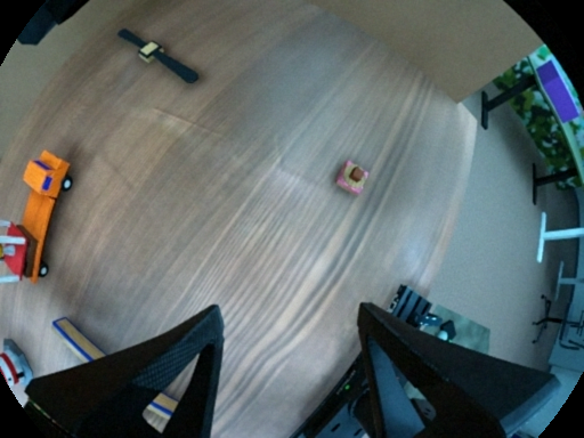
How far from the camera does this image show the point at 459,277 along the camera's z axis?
3.799ft

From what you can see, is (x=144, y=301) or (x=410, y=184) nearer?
(x=144, y=301)

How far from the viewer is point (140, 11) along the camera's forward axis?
0.26 meters

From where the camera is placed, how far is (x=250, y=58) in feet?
0.91

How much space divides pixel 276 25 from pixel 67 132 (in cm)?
39.2

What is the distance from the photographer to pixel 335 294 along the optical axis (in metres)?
0.26

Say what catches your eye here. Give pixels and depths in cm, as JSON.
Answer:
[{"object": "blue-trimmed wooden beam", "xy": [70, 332], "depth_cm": 16.9}, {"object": "lorry", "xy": [42, 197], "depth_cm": 17.0}, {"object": "pink-topped block", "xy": [350, 177], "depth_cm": 25.6}, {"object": "main rotor", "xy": [183, 71], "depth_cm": 24.0}]

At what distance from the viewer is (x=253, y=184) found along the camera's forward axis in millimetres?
256

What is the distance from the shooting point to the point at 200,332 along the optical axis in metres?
0.07

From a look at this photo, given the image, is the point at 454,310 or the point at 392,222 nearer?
the point at 392,222

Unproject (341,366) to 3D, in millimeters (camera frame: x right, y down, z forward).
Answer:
(65, 192, 247)

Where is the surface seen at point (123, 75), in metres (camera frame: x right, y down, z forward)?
(-0.268, -0.228, 0.239)

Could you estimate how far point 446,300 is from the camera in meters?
1.12

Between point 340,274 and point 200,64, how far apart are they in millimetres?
352

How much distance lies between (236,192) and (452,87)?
0.46 metres

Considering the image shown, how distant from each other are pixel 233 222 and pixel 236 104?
15.5cm

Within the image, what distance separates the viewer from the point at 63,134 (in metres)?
0.21

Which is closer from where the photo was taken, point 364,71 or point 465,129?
point 364,71
